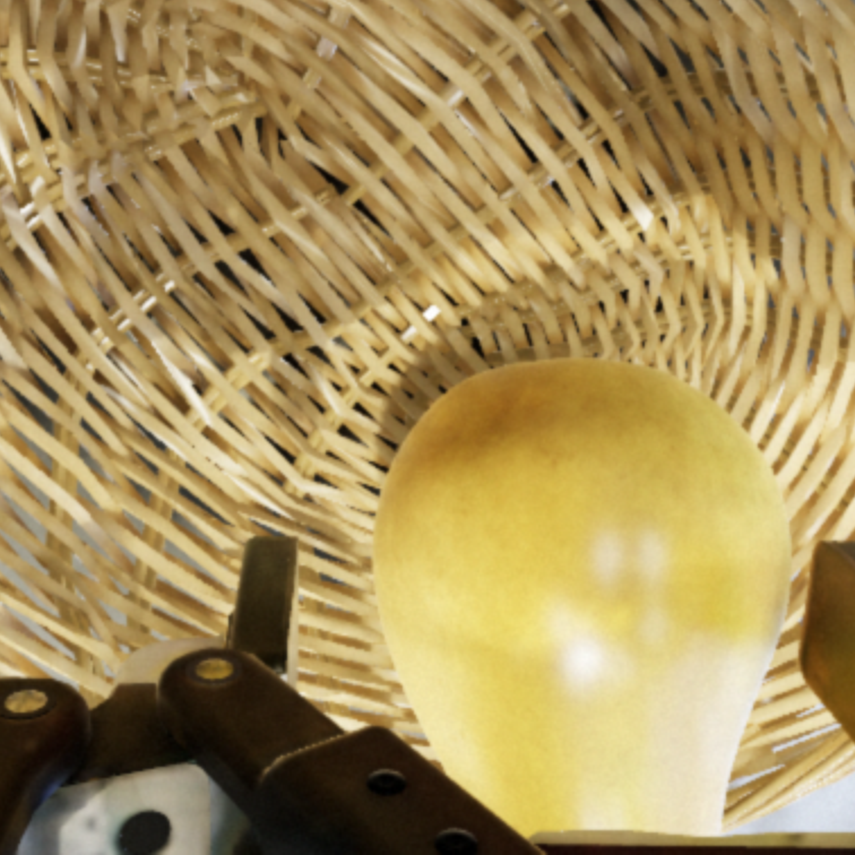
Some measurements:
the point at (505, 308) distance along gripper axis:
25 millimeters.
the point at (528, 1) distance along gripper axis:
8 millimeters.
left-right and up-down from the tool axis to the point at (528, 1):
Left 5 millimeters, up 82 millimeters.
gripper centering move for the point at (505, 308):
Left 3 millimeters, up 35 millimeters.
